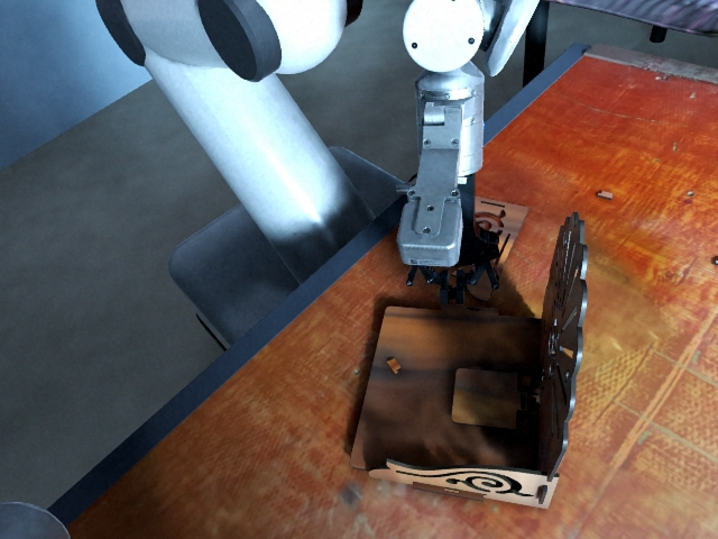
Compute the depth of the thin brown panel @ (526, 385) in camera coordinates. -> 50.1 cm
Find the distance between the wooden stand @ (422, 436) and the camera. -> 49.7 cm
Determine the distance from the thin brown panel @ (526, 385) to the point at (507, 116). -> 46.0 cm
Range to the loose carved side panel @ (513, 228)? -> 65.0 cm
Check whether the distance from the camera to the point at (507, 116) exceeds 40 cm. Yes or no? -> Yes
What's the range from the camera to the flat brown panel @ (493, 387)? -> 50.3 cm
